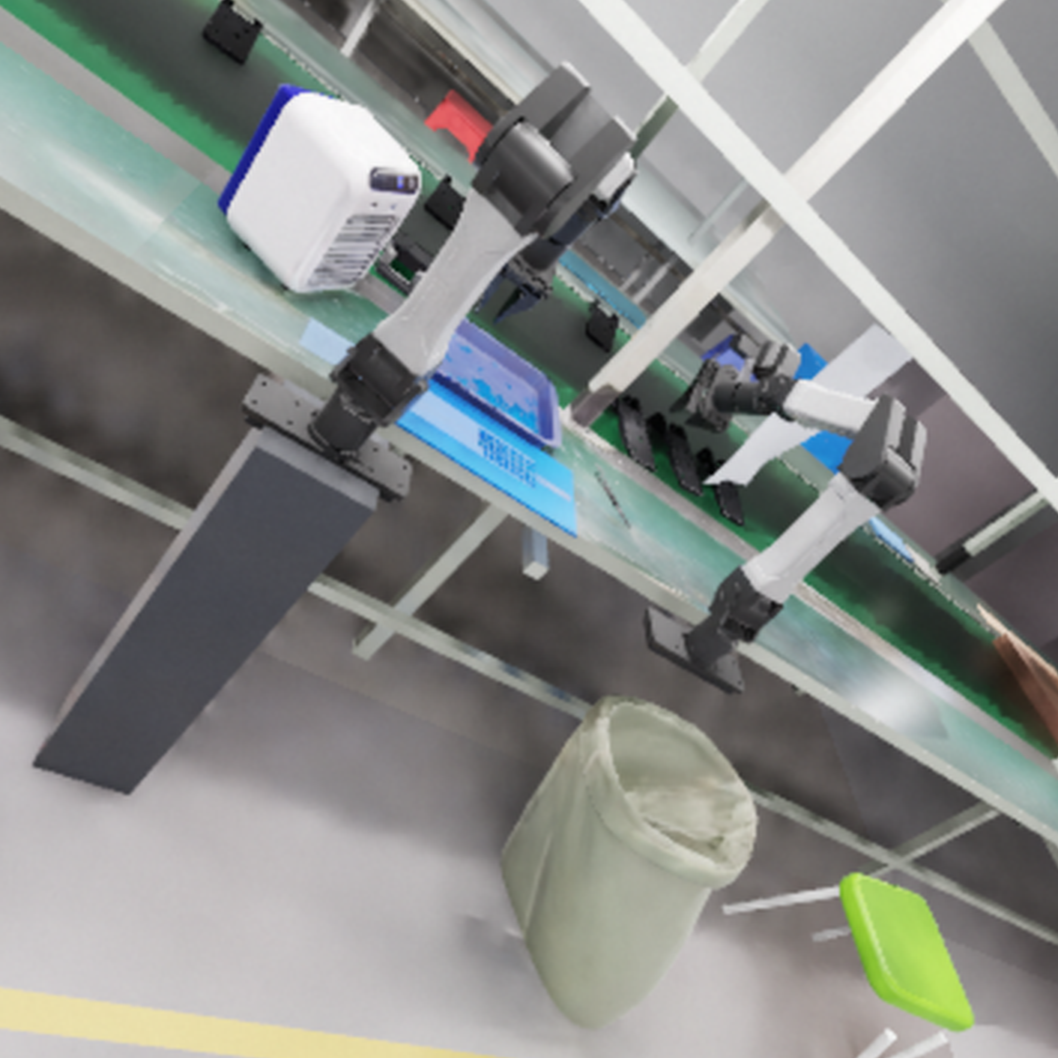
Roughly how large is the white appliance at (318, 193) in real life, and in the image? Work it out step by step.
Actual span ≈ 23.8 cm
Edge pixels: (274, 271), (366, 110)
Span in the image = √((366 - 274)² + (271 - 110)²) = 185 px
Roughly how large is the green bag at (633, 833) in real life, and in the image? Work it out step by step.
Actual span ≈ 55.8 cm
Edge pixels: (535, 968), (705, 735)
Span in the image = √((705 - 535)² + (968 - 735)²) = 288 px
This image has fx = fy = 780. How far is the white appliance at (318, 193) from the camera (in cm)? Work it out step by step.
Distance = focal length × actual span / span in the image = 780 × 23.8 / 185 = 100.3 cm
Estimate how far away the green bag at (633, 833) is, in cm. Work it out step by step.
Distance = focal length × actual span / span in the image = 780 × 55.8 / 288 = 151.1 cm
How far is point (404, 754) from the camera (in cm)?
164.6
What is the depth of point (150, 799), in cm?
123.8
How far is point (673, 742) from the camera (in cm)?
161.5
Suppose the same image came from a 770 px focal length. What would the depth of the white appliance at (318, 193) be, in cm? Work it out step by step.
Distance = focal length × actual span / span in the image = 770 × 23.8 / 185 = 99.1 cm
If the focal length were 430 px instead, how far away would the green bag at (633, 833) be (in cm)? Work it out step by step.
Distance = focal length × actual span / span in the image = 430 × 55.8 / 288 = 83.3 cm
